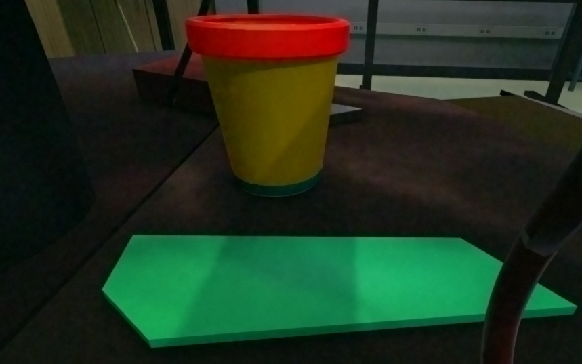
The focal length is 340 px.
The yellow tub at 254,95 sits 10.8 cm from the camera.
The photo places the flat green plate at 301,291 at a depth of 8.4 cm.
The distance from the camera to the surface at 292,142 is 11.8 cm.
The scene depth at the surface at 206,34 is 10.1 cm.
